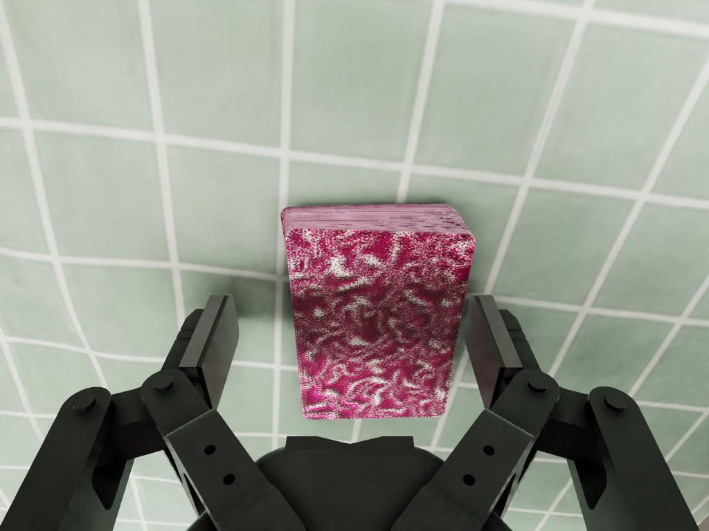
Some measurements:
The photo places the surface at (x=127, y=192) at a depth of 14.8 centimetres.
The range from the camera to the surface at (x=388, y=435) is 21.6 centimetres.
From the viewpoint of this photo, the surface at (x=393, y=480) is 9.9 centimetres away.
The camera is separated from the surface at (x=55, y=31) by 12.3 centimetres.
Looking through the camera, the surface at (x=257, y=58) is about 12.5 centimetres away.
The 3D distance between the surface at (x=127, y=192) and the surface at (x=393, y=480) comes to 12.1 centimetres.
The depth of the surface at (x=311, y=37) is 12.1 centimetres.
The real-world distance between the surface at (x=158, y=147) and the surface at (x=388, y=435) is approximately 16.2 centimetres.
